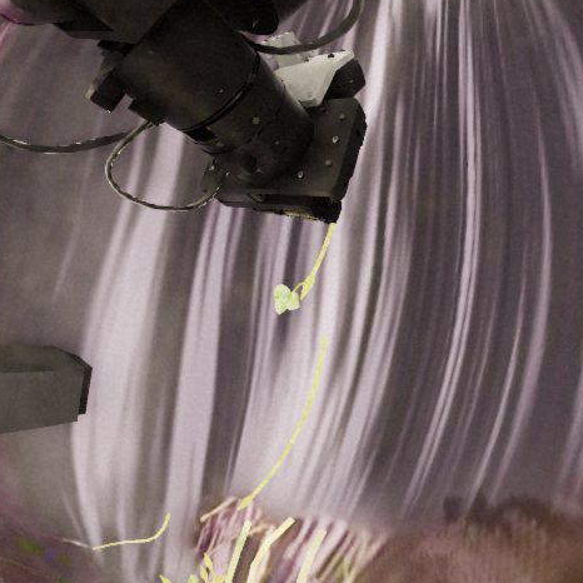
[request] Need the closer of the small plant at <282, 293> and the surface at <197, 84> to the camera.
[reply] The surface at <197, 84>
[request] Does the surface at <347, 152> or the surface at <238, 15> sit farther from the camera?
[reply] The surface at <347, 152>
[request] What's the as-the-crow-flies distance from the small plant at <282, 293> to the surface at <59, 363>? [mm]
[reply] 177 millimeters
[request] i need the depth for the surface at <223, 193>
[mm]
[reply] 210 millimeters
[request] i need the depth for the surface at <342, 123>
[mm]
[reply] 171 millimeters
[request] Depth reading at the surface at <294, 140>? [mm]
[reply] 167 millimeters
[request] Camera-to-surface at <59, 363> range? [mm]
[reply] 184 millimeters
